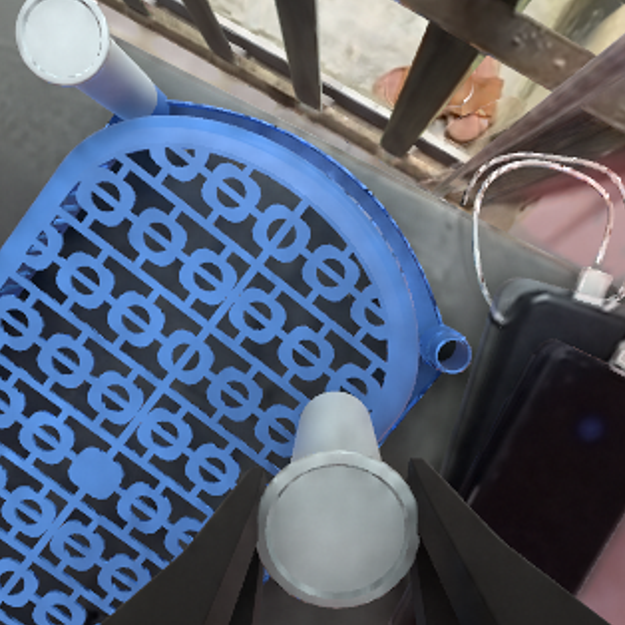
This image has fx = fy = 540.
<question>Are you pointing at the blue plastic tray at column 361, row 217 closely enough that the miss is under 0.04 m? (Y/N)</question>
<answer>Y.</answer>
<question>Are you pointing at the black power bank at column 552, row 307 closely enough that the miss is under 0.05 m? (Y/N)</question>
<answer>N.</answer>
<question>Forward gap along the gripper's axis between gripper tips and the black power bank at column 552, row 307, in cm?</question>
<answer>Around 15.3 cm forward.</answer>
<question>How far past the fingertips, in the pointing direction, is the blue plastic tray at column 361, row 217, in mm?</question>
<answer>130 mm.</answer>
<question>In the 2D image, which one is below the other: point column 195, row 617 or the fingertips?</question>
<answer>In the 2D image, point column 195, row 617 is below the fingertips.</answer>
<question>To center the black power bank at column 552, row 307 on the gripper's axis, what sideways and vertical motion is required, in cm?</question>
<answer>Go 10.8 cm right and 3.5 cm down.</answer>
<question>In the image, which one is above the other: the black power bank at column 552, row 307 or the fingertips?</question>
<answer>The black power bank at column 552, row 307 appears above the fingertips in the image.</answer>
